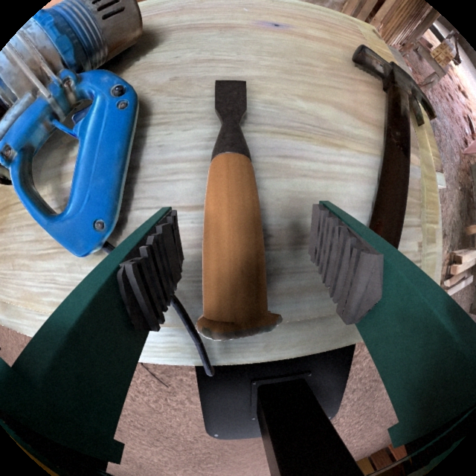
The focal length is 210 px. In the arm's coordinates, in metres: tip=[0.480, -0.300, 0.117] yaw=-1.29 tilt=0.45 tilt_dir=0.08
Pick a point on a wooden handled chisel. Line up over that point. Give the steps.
Wooden handled chisel: pixel (240, 283)
Spot straight below the gripper: (241, 232)
Gap right in the picture ~ -0.001 m
Gap up in the picture ~ -0.027 m
Picture right, in the arm's axes = (cos(yaw), sin(yaw)) = (cos(-1.29), sin(-1.29)) = (0.277, -0.961)
Picture up, in the arm's axes = (-sin(yaw), cos(yaw)) = (0.961, 0.277)
Move = gap right * picture right + gap up * picture up = -0.001 * (0.277, -0.961) + (-0.027) * (0.961, 0.277) = (-0.026, -0.007) m
Target = tip + move = (0.480, -0.300) + (-0.026, -0.007) = (0.454, -0.307) m
Distance to move = sqrt((-0.026)**2 + (-0.007)**2) = 0.027 m
Lined up before the move (within 0.02 m)? 0.027 >= 0.02, so no
